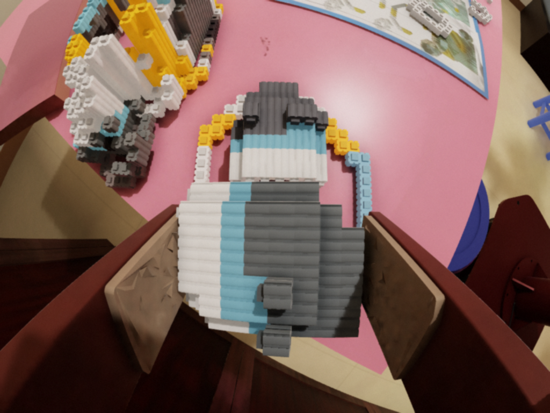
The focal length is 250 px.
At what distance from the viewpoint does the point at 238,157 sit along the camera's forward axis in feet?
0.329

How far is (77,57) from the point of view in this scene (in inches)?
3.21

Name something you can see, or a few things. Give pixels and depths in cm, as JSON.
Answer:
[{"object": "white open block ring", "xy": [482, 17], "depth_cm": 14.1}, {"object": "blue stool", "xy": [540, 120], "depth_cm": 71.1}, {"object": "big multicolour block model", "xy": [98, 104], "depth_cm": 8.4}]

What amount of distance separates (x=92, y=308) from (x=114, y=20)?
0.193 metres

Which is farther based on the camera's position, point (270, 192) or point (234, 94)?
point (234, 94)

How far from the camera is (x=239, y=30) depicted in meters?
0.133

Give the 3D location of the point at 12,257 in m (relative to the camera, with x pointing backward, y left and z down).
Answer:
(-0.271, 0.473, 0.092)

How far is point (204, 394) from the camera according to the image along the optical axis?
0.356m

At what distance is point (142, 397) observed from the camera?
0.262m

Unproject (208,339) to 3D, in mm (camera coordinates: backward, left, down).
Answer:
(-568, 169, 340)

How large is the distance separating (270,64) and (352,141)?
0.065 m

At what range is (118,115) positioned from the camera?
100 millimetres

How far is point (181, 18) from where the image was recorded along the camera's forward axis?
95mm

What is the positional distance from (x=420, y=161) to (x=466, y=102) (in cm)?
7.3

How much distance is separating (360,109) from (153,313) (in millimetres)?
135

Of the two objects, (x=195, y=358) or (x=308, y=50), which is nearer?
(x=308, y=50)

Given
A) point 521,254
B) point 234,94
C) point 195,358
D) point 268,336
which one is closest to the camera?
point 268,336

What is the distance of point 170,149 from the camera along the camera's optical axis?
0.123 m
